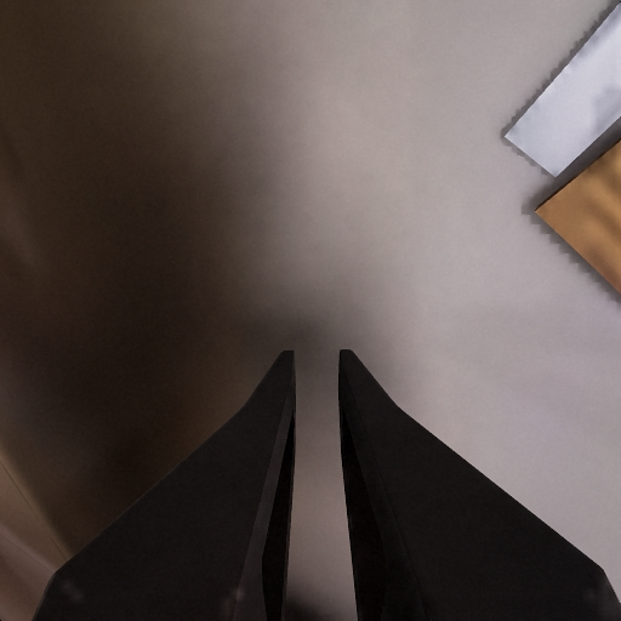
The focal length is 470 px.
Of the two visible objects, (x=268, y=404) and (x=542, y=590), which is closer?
(x=542, y=590)

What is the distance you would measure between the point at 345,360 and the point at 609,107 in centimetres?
7.0

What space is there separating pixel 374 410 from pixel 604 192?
0.060m

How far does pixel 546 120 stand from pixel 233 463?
84 millimetres

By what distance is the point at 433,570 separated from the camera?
47mm

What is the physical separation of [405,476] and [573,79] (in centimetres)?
7.6

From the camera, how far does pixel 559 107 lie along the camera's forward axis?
88 millimetres

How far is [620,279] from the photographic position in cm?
9.6

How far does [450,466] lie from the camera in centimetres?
6.5

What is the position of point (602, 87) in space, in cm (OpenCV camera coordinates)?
(5.2, -3.9, 8.4)

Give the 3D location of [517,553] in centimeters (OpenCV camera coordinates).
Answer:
(2.1, 2.5, 4.9)

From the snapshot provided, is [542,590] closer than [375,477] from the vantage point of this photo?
Yes

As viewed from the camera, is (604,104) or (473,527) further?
(604,104)

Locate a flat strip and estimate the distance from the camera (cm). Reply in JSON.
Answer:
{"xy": [598, 98], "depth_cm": 8.5}

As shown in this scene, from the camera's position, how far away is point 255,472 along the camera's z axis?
6.4 centimetres

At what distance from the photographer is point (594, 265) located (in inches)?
3.82

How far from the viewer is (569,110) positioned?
8.8 centimetres

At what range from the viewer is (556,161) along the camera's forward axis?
3.66 inches
